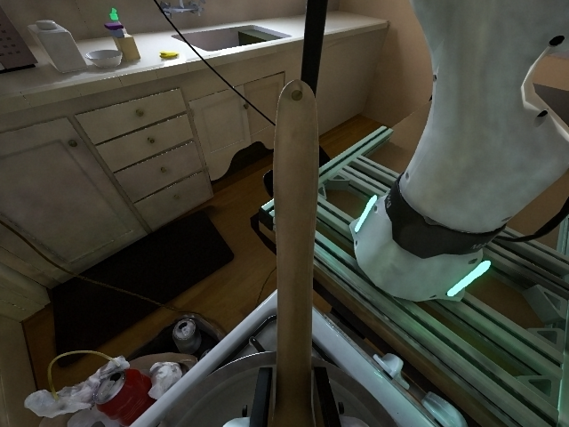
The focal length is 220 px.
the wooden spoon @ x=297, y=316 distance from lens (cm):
11.6
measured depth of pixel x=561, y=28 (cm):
13.0
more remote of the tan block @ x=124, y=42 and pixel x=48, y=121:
tan block @ x=124, y=42
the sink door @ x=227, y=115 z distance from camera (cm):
142.4
